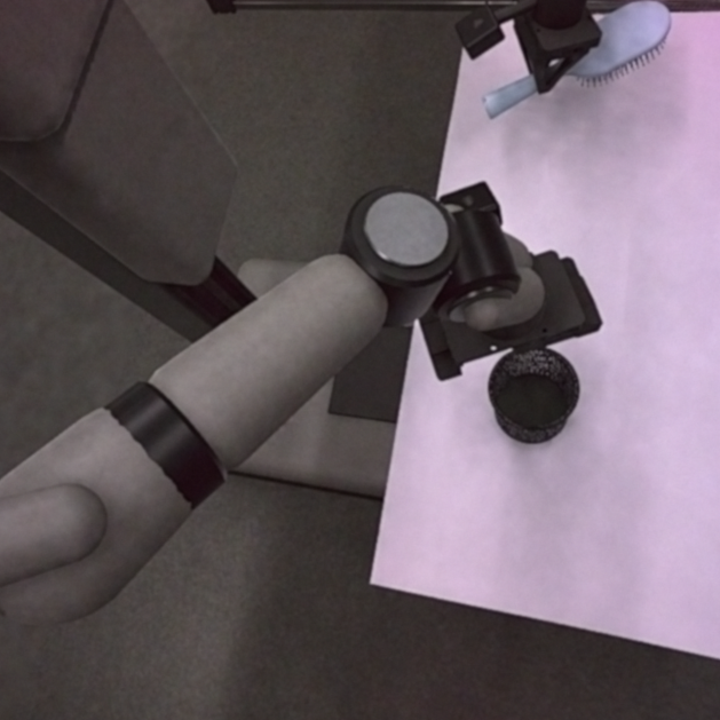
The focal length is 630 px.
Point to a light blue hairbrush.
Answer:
[640, 33]

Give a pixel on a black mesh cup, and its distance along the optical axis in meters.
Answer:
(544, 409), 0.730 meters

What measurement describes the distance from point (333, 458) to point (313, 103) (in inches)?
41.39

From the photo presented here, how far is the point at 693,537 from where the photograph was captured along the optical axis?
66.0 centimetres

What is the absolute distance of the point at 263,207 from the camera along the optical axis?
5.523 ft

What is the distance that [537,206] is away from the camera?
0.814 metres

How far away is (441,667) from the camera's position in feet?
4.105

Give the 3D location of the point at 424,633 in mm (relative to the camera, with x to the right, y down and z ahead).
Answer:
(130, 554, 1277)

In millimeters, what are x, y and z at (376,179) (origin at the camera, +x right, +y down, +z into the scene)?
(42, -469, 1630)

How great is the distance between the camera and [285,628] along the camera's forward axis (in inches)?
52.83

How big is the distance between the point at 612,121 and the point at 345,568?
3.257 ft

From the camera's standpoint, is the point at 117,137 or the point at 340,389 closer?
the point at 117,137

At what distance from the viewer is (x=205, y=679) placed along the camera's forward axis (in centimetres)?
134.8

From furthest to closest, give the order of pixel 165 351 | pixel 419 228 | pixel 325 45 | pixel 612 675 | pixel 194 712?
pixel 325 45
pixel 165 351
pixel 194 712
pixel 612 675
pixel 419 228

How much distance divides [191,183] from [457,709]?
3.590ft

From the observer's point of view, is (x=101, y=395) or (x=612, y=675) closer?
(x=612, y=675)

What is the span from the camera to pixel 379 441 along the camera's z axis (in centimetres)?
121.4

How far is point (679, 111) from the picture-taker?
809mm

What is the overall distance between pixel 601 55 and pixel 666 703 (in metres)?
1.101
